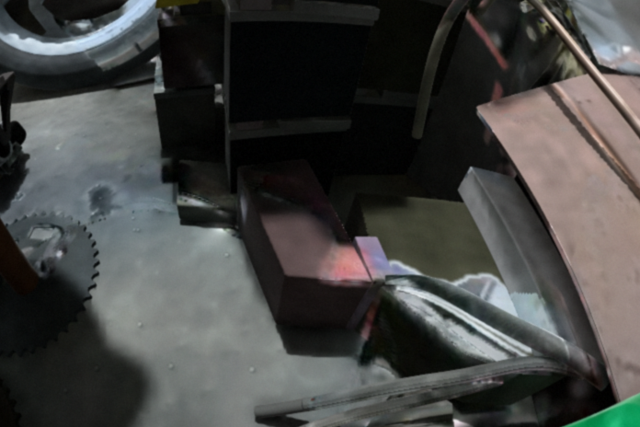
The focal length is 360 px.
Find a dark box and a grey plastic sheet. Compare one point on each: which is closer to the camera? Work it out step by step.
Dark box: at (295, 245), depth ~ 23.6 cm
Grey plastic sheet: at (606, 22), depth ~ 19.0 cm
Compare the depths: 19.0 < 23.6
Answer: grey plastic sheet
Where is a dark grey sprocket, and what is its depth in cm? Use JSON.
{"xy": [9, 306], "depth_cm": 25.2}
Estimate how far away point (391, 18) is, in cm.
25.6
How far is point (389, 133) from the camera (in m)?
0.36
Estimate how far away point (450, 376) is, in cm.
17.9
